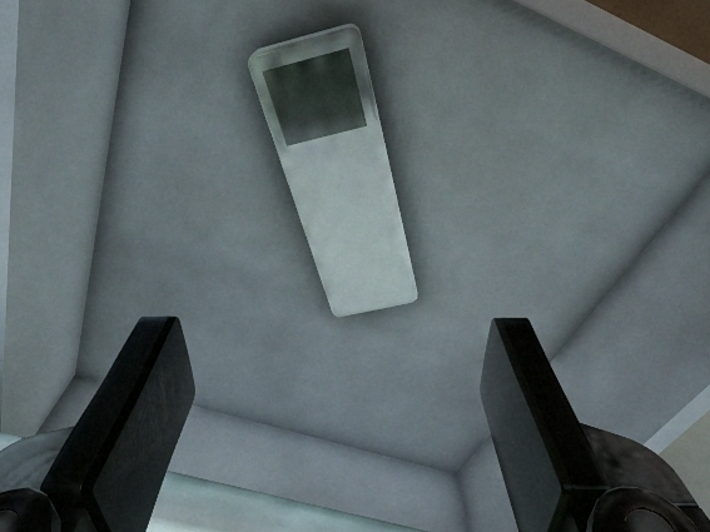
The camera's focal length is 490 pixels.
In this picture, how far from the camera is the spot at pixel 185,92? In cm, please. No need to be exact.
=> Maybe 19 cm.
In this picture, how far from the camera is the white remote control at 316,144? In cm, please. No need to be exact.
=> Maybe 19 cm.
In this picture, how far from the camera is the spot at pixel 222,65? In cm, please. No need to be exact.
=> Maybe 19 cm.
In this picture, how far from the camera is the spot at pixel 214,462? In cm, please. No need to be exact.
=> Maybe 26 cm.
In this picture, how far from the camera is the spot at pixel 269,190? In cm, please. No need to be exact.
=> Maybe 22 cm.
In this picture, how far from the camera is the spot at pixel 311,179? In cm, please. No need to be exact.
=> Maybe 19 cm.
